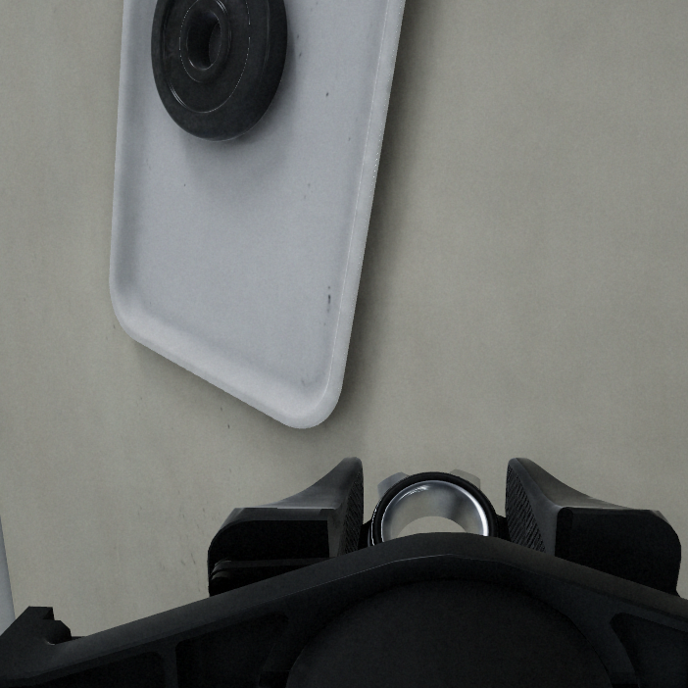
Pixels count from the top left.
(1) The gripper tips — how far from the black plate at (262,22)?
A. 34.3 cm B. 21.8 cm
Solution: B.
